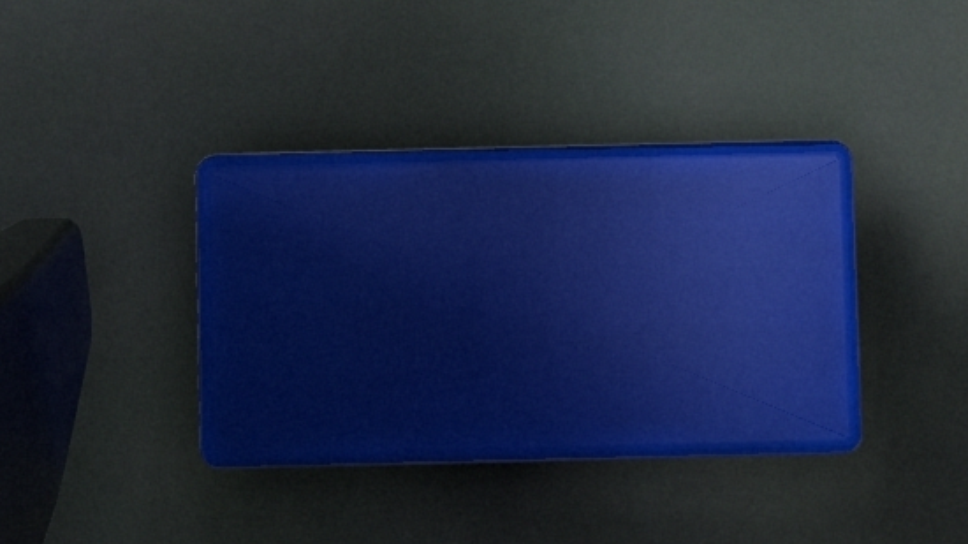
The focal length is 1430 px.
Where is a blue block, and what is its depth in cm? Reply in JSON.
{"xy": [486, 245], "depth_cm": 11.9}
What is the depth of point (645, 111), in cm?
13.6
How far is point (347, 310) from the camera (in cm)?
11.9
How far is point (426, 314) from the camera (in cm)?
11.9
